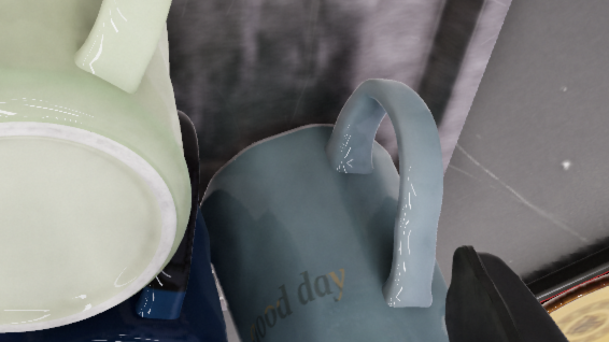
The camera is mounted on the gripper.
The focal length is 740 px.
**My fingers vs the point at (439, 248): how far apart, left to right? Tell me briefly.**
Probably 4.6 inches right.

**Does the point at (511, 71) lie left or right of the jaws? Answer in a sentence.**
I'm going with right.

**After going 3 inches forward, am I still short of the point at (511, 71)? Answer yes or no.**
yes

